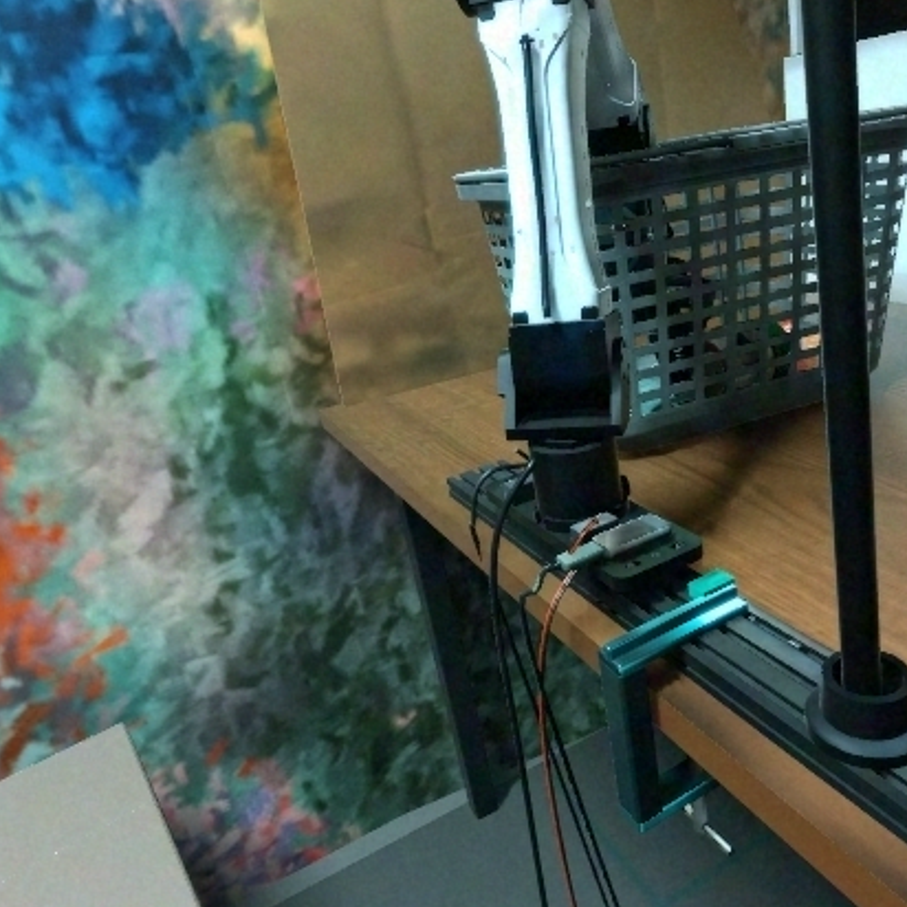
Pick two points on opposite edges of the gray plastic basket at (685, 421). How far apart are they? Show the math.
True span ≈ 28.0 cm
Opposite edges: (697, 134), (726, 427)
Apparent span = √((726 − 697)² + (427 − 134)²) = 294 px
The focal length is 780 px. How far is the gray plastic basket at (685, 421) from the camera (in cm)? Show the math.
Distance = focal length × true span ÷ apparent span = 780 × 28.0 ÷ 294 = 74.3 cm
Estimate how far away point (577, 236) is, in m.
0.500
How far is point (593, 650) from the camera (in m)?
0.502
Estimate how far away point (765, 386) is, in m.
0.777
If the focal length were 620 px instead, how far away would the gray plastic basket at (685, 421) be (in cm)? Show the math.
Distance = focal length × true span ÷ apparent span = 620 × 28.0 ÷ 294 = 59.0 cm
